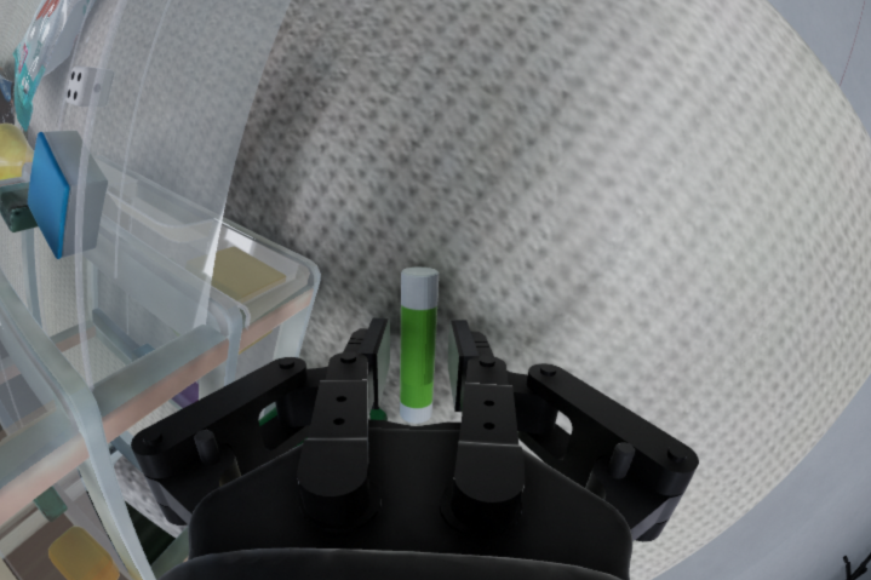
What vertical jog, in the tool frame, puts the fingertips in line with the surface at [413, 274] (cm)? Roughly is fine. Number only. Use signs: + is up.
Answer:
3
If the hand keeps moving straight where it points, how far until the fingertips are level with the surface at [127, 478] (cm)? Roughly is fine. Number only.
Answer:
4
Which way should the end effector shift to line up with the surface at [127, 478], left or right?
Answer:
left
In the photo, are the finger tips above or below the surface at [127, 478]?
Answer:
above
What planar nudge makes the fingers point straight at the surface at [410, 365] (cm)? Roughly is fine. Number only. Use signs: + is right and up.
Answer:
(0, -1)
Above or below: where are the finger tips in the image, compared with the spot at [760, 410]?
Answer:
above
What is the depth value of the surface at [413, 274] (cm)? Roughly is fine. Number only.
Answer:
15
